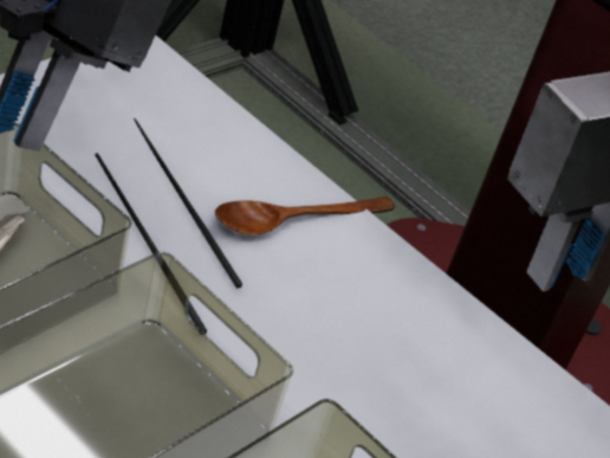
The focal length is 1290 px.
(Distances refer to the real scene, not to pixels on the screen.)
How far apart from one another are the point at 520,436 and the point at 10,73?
49.8cm

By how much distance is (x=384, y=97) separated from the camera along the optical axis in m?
2.520

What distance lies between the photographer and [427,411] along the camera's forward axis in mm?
1052

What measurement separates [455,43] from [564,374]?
5.631 ft

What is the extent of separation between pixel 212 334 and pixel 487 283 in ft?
1.429

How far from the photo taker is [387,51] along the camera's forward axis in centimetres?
264.5

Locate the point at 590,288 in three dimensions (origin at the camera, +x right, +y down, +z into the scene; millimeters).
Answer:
(308, 64, 1396)

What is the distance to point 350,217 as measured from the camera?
3.972ft

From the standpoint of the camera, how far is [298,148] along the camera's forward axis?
2.333m

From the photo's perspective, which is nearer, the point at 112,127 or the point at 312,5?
the point at 112,127

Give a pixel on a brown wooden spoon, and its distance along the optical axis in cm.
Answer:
(261, 219), 118.1 cm

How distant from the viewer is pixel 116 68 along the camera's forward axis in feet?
4.273

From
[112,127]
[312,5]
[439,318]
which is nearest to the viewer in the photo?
[439,318]

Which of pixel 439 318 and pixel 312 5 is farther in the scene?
pixel 312 5

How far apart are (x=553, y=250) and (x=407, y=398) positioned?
19.0 centimetres

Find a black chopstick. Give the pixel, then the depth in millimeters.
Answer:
(193,214), 1164 millimeters

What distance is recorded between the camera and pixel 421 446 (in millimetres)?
1022

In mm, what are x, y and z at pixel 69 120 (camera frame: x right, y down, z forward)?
(-223, -103, 1228)

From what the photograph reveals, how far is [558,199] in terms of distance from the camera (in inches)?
34.59
